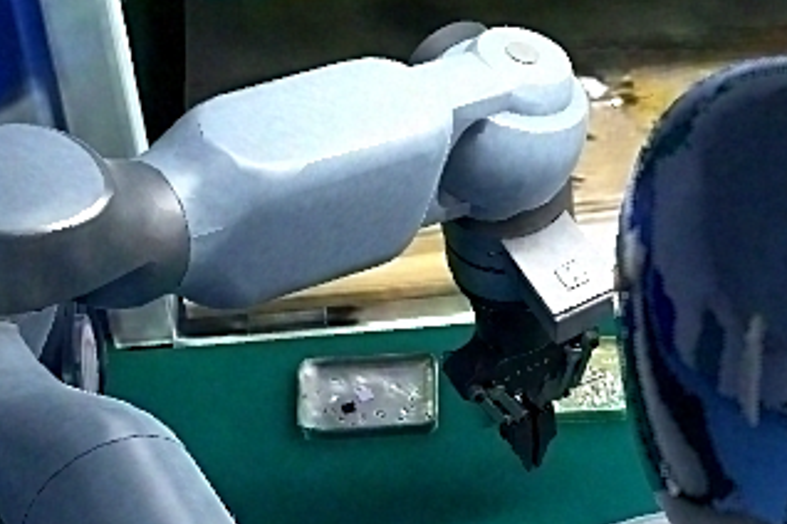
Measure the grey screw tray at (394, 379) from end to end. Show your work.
True span ≈ 9.0 cm
Opposite edges: (297, 400), (437, 392)
Span in pixels = sqrt((437 - 297)^2 + (400 - 392)^2) = 140 px
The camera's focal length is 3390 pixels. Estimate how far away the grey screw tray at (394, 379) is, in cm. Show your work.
Depth = focal length * true span / span in pixels = 3390 * 9.0 / 140 = 217.9 cm
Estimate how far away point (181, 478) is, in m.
1.50
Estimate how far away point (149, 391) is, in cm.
220.4
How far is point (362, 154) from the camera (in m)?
1.72
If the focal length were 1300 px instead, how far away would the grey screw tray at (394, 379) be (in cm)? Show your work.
Depth = focal length * true span / span in pixels = 1300 * 9.0 / 140 = 83.6 cm
